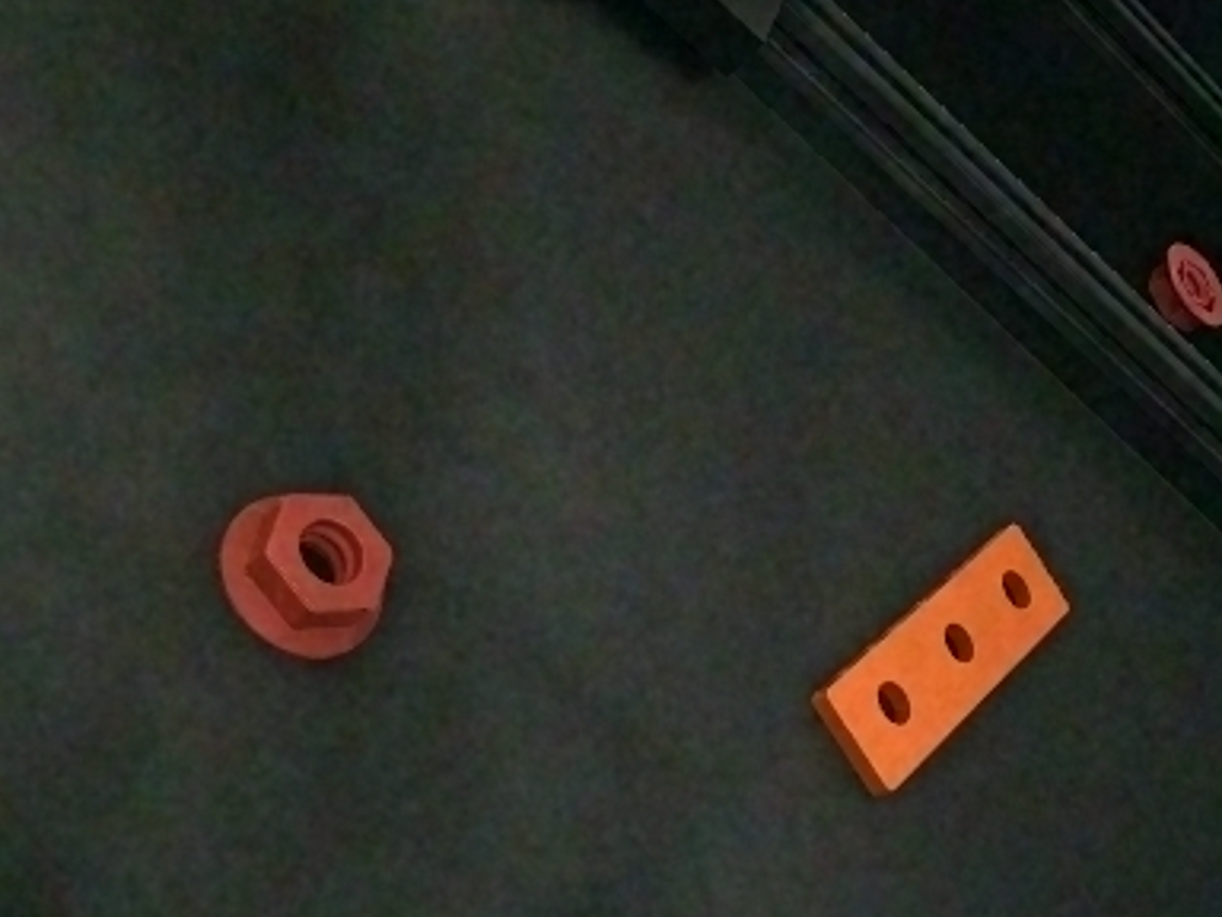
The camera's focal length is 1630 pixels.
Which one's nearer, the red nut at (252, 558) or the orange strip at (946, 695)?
The red nut.
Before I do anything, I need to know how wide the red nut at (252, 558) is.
Roughly 3.0 centimetres.
